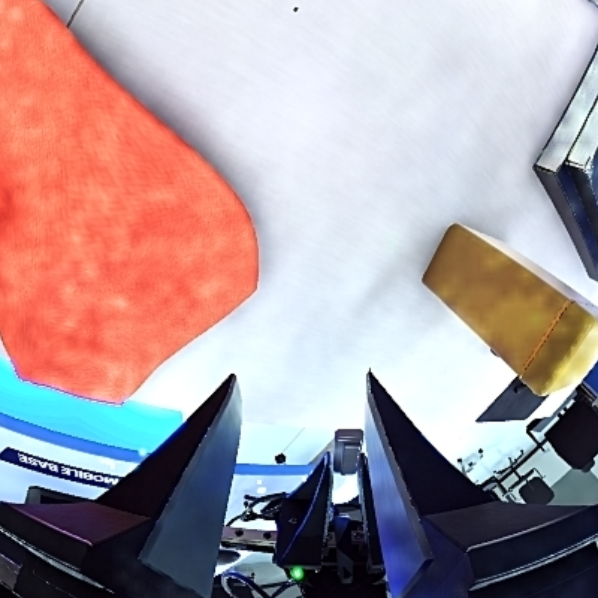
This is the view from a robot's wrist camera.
**How far from the camera would you say the surface at <293, 198> is (centimeters)?**
18.5 cm

**Check which of the orange rag seen at <59, 178> and the surface at <404, 148> is farther from the camera.**
the surface at <404, 148>

**Could you check which is nearer to the camera, the surface at <591, 79> or the surface at <183, 202>?**
the surface at <183, 202>

**Measure how much further back the surface at <219, 377> is relative to the yellow canister seen at <504, 302>. Answer in centimeters.**
6.9 cm

**Quick one: the surface at <124, 251> or the surface at <491, 375>, which is farther out from the camera?**
the surface at <491, 375>

